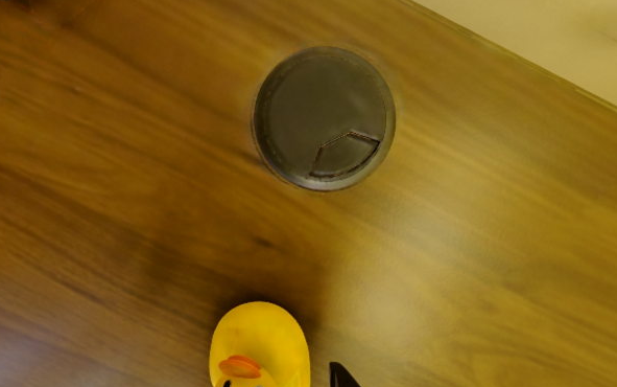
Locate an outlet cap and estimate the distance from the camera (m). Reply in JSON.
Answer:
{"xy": [359, 149], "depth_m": 0.122}

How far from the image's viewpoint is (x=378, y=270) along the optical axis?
0.428 ft

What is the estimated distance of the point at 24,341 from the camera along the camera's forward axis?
0.460 ft

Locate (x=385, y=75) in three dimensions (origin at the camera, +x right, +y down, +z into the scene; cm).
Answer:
(3.8, -5.8, 11.9)

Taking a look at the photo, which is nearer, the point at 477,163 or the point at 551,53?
the point at 477,163

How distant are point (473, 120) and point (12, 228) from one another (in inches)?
9.87

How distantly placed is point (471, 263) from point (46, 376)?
248 millimetres

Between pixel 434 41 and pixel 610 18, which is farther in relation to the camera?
pixel 610 18

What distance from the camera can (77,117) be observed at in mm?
125

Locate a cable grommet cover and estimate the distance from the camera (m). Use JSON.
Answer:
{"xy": [363, 106], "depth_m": 0.119}

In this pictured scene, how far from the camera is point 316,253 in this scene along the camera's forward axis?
0.427 ft

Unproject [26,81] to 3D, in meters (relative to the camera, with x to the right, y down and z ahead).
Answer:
(-0.145, -0.058, 0.124)

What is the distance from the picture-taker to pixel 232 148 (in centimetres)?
12.5

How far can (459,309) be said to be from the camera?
132mm

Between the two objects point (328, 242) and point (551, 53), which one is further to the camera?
point (551, 53)

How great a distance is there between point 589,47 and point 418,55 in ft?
2.73

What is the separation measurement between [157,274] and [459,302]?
0.539 ft

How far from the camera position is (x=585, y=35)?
0.57 m

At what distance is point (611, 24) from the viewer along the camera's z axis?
52.1 centimetres
